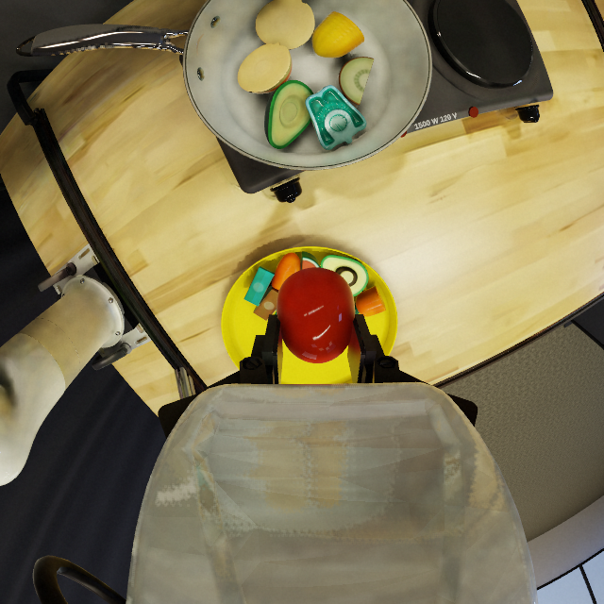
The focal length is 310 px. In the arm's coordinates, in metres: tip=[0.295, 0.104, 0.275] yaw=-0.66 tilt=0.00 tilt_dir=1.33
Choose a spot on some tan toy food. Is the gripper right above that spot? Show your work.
Tan toy food: at (293, 20)
Where the gripper would land: (308, 239)
Error right in the picture ≈ -0.016 m
Error up in the picture ≈ 0.238 m
Picture right, in the arm's axes = (cos(yaw), sin(yaw)) = (cos(-0.66), sin(-0.66)) = (0.790, -0.613)
Picture up, in the arm's axes = (-sin(yaw), cos(yaw)) = (0.613, 0.790)
Move = error right · picture right + error up · picture up = -0.016 · (0.790, -0.613) + 0.238 · (0.613, 0.790) = (0.133, 0.198) m
Goal = tip + move = (0.295, 0.104) + (0.133, 0.198) = (0.428, 0.302) m
Distance to move = √(0.133² + 0.198²) = 0.239 m
Lined up (within 0.02 m)? 0.239 ≥ 0.02, so no
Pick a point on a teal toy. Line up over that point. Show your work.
Teal toy: at (340, 122)
Where the gripper would land: (308, 239)
Error right in the picture ≈ 0.027 m
Error up in the picture ≈ 0.137 m
Picture right, in the arm's axes = (cos(yaw), sin(yaw)) = (cos(-0.66), sin(-0.66)) = (0.790, -0.613)
Picture up, in the arm's axes = (-sin(yaw), cos(yaw)) = (0.613, 0.790)
Move = error right · picture right + error up · picture up = 0.027 · (0.790, -0.613) + 0.137 · (0.613, 0.790) = (0.105, 0.092) m
Goal = tip + move = (0.295, 0.104) + (0.105, 0.092) = (0.400, 0.196) m
Distance to move = √(0.105² + 0.092²) = 0.140 m
Lined up to begin with (within 0.02 m)? 0.140 ≥ 0.02, so no
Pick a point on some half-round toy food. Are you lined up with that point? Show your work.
Half-round toy food: at (356, 83)
Where the gripper would land: (308, 239)
Error right in the picture ≈ 0.041 m
Error up in the picture ≈ 0.174 m
Picture right, in the arm's axes = (cos(yaw), sin(yaw)) = (cos(-0.66), sin(-0.66)) = (0.790, -0.613)
Picture up, in the arm's axes = (-sin(yaw), cos(yaw)) = (0.613, 0.790)
Move = error right · picture right + error up · picture up = 0.041 · (0.790, -0.613) + 0.174 · (0.613, 0.790) = (0.139, 0.112) m
Goal = tip + move = (0.295, 0.104) + (0.139, 0.112) = (0.434, 0.216) m
Distance to move = √(0.139² + 0.112²) = 0.179 m
Lined up (within 0.02 m)? 0.179 ≥ 0.02, so no
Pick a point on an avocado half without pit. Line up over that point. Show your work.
Avocado half without pit: at (279, 132)
Where the gripper would land: (308, 239)
Error right in the picture ≈ -0.027 m
Error up in the picture ≈ 0.126 m
Picture right, in the arm's axes = (cos(yaw), sin(yaw)) = (cos(-0.66), sin(-0.66)) = (0.790, -0.613)
Picture up, in the arm's axes = (-sin(yaw), cos(yaw)) = (0.613, 0.790)
Move = error right · picture right + error up · picture up = -0.027 · (0.790, -0.613) + 0.126 · (0.613, 0.790) = (0.056, 0.116) m
Goal = tip + move = (0.295, 0.104) + (0.056, 0.116) = (0.351, 0.220) m
Distance to move = √(0.056² + 0.116²) = 0.129 m
Lined up to begin with (within 0.02 m)? 0.129 ≥ 0.02, so no
